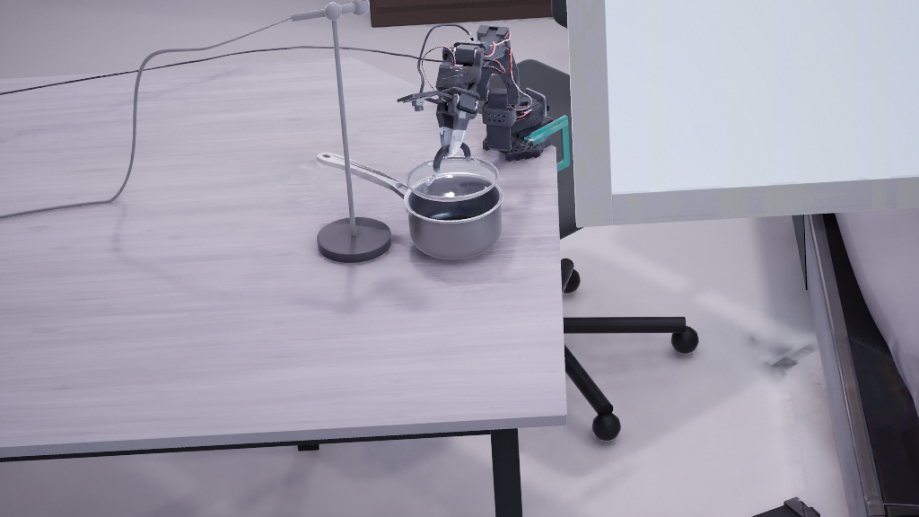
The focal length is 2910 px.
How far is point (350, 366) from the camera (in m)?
4.299
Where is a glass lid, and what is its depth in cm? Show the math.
Location: (449, 174)
Endpoints: (435, 155), (468, 199)
Apparent size = √((468 - 435)² + (199 - 155)²) = 55 px
True size ≈ 8.7 cm
Distance from the camera = focal length × true size / apparent size = 2910 × 8.7 / 55 = 460.3 cm
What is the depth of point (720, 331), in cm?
570.1
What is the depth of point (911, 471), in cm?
484.9
